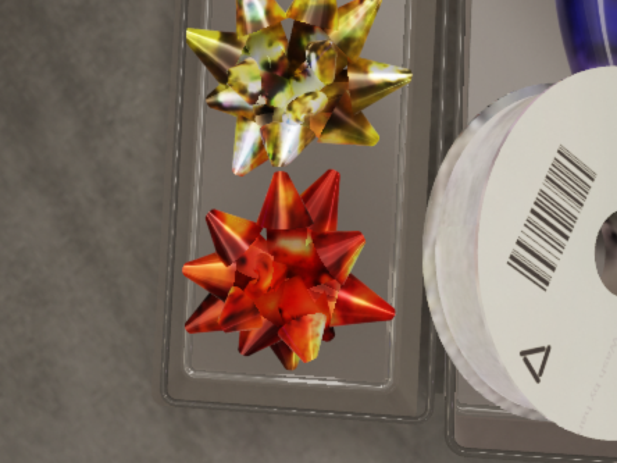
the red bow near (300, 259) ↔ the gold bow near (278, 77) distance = 0.058 metres.
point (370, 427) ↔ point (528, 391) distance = 0.095 metres.
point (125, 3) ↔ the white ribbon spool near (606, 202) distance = 0.167 metres.
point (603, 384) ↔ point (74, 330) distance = 0.163 metres.
